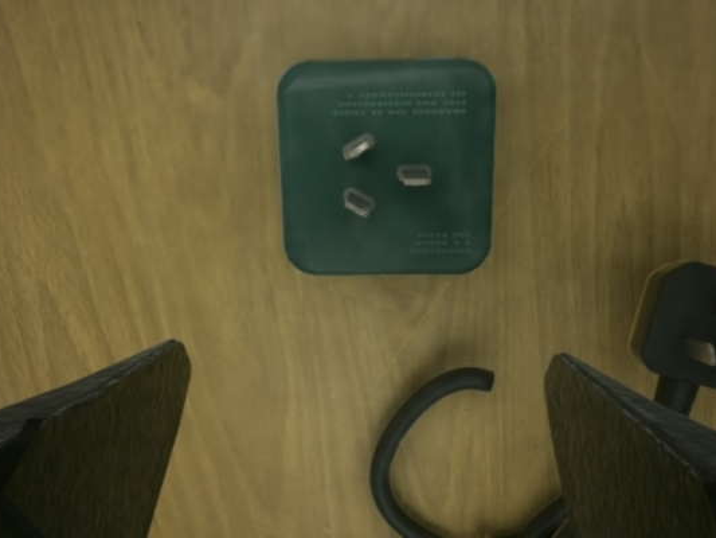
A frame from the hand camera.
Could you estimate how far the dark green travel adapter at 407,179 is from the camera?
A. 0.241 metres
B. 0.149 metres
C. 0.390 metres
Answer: B
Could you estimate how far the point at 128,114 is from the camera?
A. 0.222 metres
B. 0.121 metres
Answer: A
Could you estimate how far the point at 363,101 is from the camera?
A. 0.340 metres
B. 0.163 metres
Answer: B
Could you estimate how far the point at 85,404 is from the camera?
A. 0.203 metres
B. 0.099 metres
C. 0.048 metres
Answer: B
